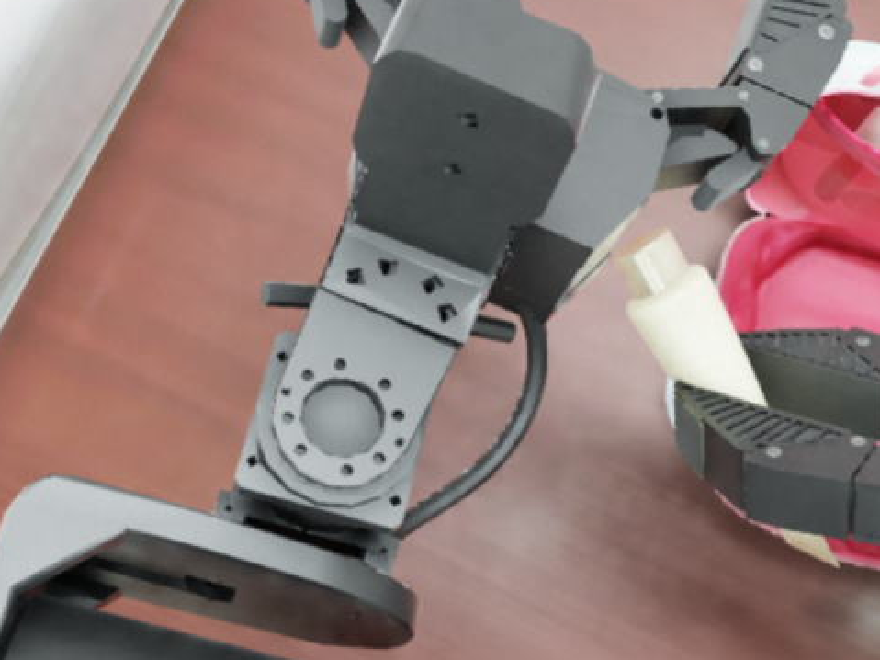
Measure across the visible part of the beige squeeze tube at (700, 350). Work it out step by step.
Real size: about 2.8 cm
Edge pixels: (665, 371), (736, 331)
Size in the image = sqrt((736 - 665)^2 + (371 - 331)^2) = 81 px
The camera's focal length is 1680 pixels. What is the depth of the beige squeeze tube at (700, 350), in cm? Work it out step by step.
Distance from the camera = focal length * real size / size in the image = 1680 * 2.8 / 81 = 58.1 cm
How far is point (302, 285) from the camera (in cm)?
45.0
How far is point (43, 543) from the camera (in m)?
0.395
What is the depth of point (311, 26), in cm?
79.0
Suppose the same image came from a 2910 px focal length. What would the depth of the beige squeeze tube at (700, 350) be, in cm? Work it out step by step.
Distance from the camera = focal length * real size / size in the image = 2910 * 2.8 / 81 = 100.6 cm
